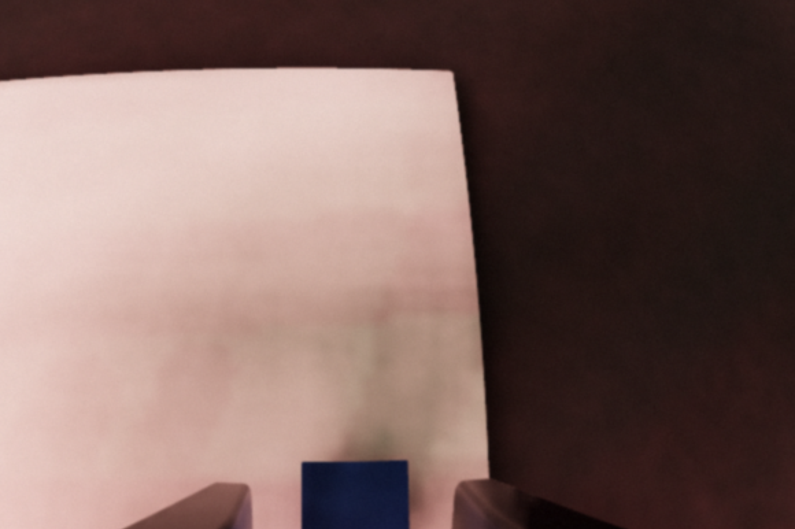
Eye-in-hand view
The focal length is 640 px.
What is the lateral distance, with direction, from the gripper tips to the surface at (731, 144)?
Right by 9.2 cm
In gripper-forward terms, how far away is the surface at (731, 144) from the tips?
Approx. 6.1 cm
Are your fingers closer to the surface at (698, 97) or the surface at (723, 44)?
The surface at (698, 97)
